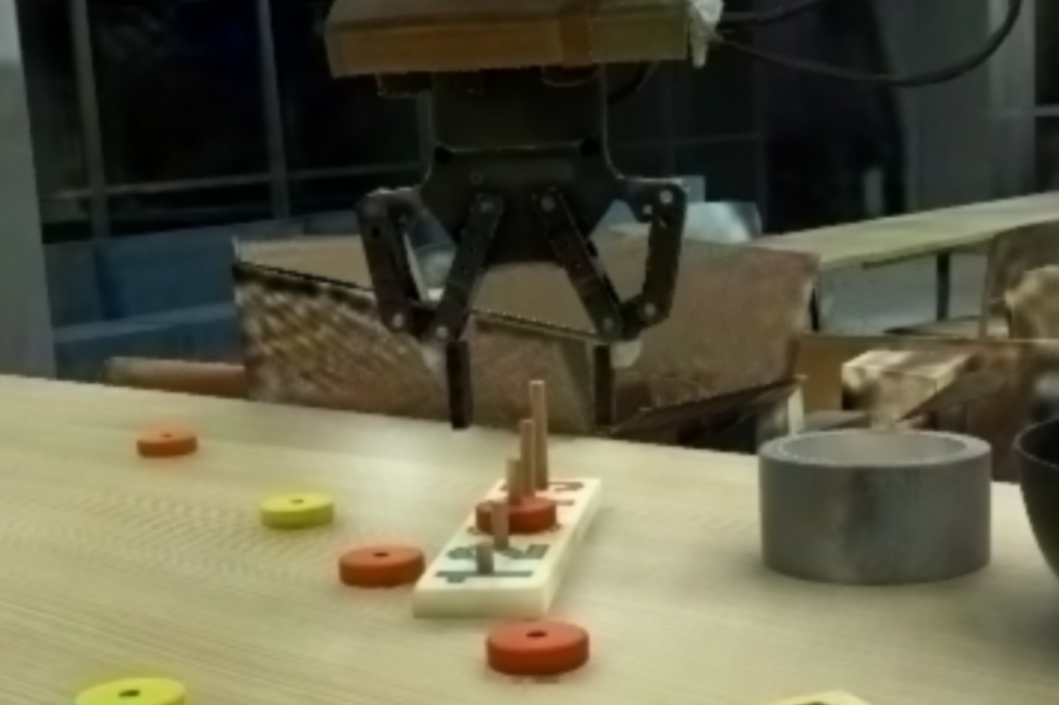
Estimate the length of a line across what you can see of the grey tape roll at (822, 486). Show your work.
Physical span ~ 9.3 cm
Opposite edges: (758, 507), (989, 507)
Span in pixels = 989 - 758 = 231 px
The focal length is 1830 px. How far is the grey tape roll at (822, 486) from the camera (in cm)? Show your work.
Distance = focal length * physical span / span in pixels = 1830 * 9.3 / 231 = 73.7 cm
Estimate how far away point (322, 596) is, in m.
0.767
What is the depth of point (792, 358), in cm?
125.4
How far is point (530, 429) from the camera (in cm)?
84.7
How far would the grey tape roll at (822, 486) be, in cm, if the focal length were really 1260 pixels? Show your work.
Distance = focal length * physical span / span in pixels = 1260 * 9.3 / 231 = 50.7 cm
